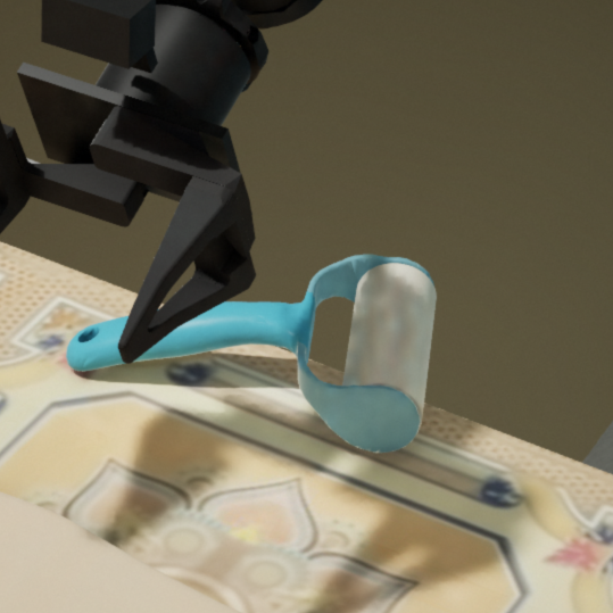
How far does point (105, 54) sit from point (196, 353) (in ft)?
0.841

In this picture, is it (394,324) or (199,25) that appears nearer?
(199,25)

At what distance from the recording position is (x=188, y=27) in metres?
1.517

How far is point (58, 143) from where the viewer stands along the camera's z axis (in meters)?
1.548

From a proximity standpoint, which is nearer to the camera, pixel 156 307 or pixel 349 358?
pixel 156 307

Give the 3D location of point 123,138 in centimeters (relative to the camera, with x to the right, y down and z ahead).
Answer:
(-7.8, -7.2, 148.4)

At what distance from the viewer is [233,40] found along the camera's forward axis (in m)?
1.524

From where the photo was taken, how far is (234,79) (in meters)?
1.526

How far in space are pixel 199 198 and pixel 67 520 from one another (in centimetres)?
20.0

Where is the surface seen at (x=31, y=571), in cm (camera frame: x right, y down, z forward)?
(-12.4, 11.9, 155.6)

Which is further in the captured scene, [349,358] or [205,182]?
[349,358]

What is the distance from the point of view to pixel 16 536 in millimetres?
1575

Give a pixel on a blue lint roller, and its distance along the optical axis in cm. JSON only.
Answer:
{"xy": [391, 380], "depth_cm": 161.8}

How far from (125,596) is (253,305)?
17.9 centimetres

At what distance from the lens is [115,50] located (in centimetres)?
143.7

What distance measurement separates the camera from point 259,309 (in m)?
1.654

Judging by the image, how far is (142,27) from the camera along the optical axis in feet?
4.721

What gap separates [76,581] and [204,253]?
17.2 centimetres
